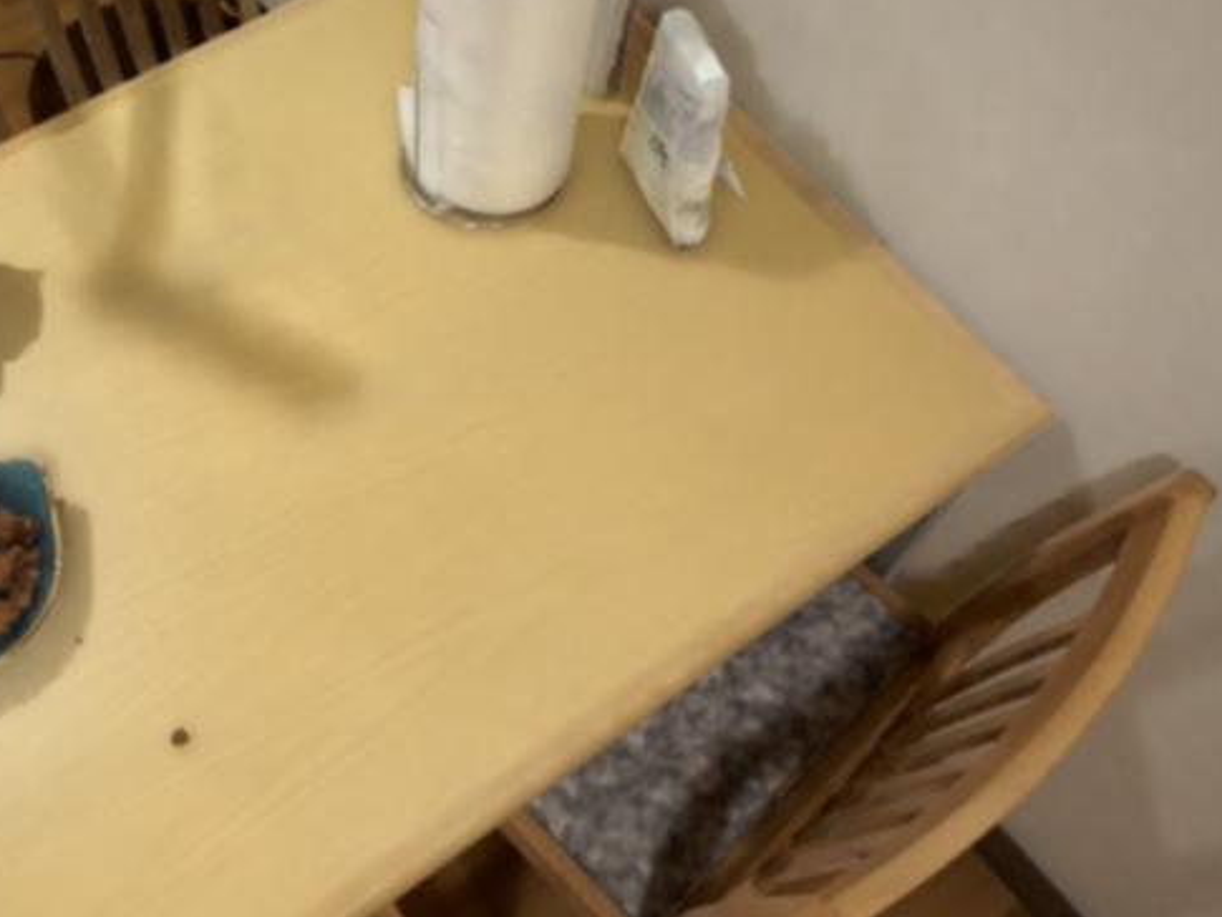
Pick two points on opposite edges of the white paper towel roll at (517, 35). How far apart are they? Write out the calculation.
True size ≈ 11.9 cm
Edge pixels: (444, 35), (591, 35)
Size in the image = 591 - 444 = 147 px
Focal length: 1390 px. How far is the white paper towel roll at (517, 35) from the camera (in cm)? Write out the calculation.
Distance from the camera = focal length * true size / size in the image = 1390 * 11.9 / 147 = 112.5 cm
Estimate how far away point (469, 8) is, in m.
1.034
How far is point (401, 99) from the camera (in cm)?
128.2
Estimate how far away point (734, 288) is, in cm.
121.3
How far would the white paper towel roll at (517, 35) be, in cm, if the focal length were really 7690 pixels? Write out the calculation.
Distance from the camera = focal length * true size / size in the image = 7690 * 11.9 / 147 = 622.5 cm
